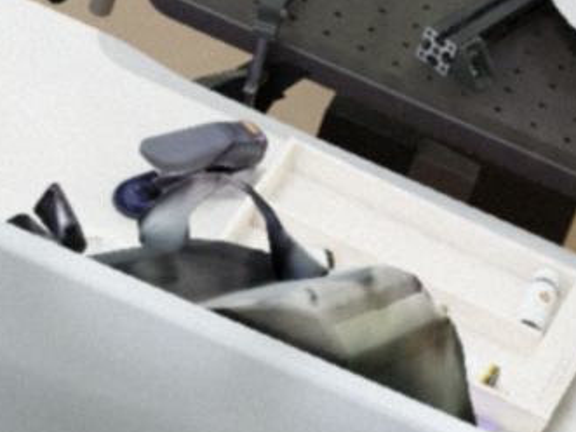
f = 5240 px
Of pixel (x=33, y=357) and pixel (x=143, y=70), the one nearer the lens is pixel (x=33, y=357).
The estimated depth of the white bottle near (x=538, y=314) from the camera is 13.1ft.
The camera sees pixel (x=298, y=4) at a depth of 13.8ft.
